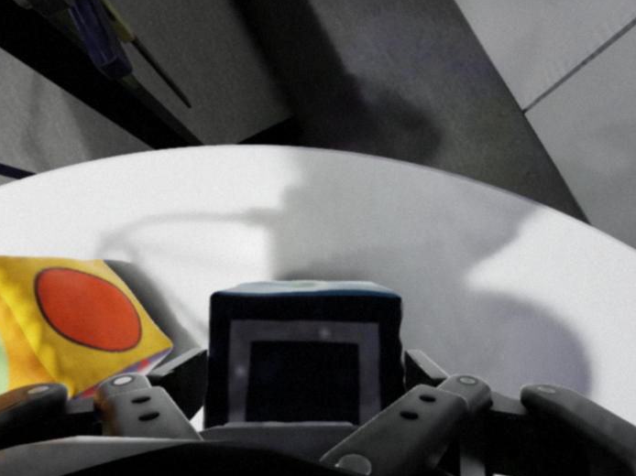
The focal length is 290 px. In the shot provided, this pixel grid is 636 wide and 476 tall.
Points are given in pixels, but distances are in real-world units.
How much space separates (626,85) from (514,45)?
0.329 metres

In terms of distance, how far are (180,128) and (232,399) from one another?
658 millimetres

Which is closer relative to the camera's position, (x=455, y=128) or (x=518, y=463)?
(x=518, y=463)

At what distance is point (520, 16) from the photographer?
0.803 meters

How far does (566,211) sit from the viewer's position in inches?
35.47

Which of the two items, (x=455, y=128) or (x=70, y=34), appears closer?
(x=70, y=34)

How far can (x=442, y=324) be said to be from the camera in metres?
0.184

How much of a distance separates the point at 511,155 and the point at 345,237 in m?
0.991

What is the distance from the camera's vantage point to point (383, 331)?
0.354ft

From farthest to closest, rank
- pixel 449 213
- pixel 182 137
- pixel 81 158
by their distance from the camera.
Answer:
pixel 81 158 > pixel 182 137 > pixel 449 213

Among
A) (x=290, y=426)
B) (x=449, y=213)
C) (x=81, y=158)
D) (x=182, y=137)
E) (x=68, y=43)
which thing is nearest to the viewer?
(x=290, y=426)

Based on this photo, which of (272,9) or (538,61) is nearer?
(538,61)

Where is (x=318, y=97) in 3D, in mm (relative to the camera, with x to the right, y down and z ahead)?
(4, -463, 980)

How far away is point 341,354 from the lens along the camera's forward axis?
0.348 ft

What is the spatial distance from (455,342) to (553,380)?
6.5 centimetres

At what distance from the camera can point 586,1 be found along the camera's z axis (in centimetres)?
64.7

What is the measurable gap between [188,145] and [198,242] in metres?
0.531

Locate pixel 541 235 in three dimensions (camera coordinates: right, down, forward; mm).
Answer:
(146, -1, 187)

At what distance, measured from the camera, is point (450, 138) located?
0.944 m

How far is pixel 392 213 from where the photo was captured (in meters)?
0.193

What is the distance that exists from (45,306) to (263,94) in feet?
3.274

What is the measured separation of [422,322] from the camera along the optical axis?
18.5 cm

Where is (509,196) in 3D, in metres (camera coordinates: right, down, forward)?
(0.127, -0.027, 0.190)
